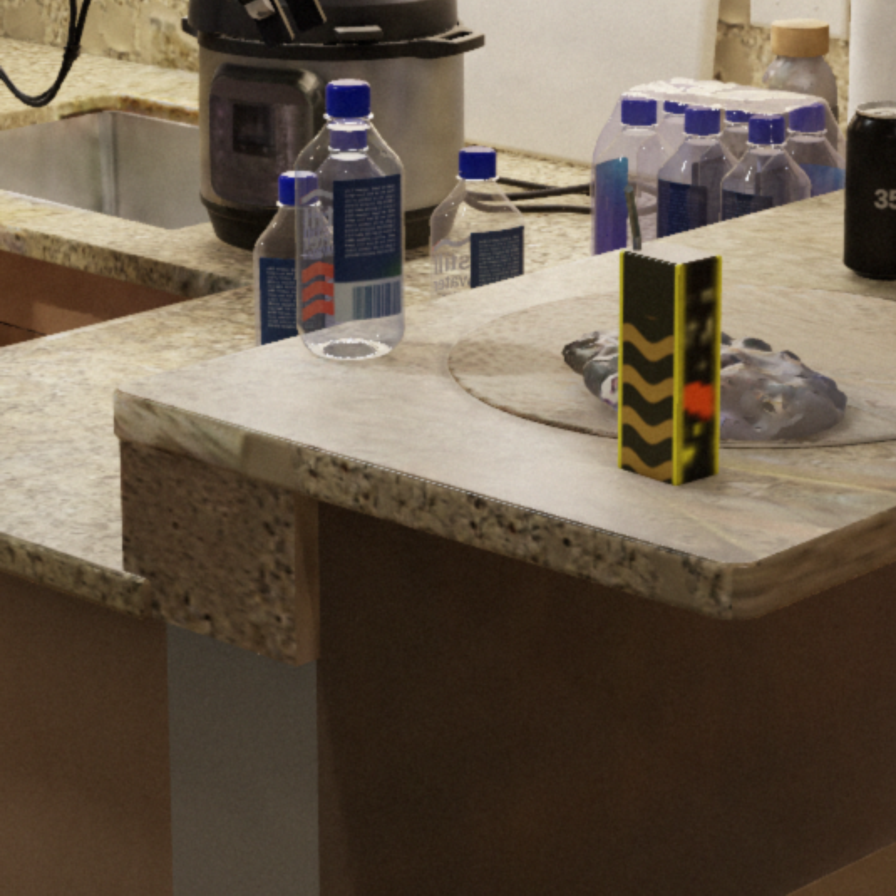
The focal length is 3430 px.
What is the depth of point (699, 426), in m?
1.999
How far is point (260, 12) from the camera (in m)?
2.554
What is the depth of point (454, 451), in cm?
205.9
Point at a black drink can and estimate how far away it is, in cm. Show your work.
Pixel: (886, 144)
Edge pixels: (887, 281), (893, 100)
Span in the image = sqrt((893 - 887)^2 + (281 - 100)^2) = 181 px
True span ≈ 13.4 cm
Depth = focal length * true span / span in the image = 3430 * 13.4 / 181 = 253.9 cm
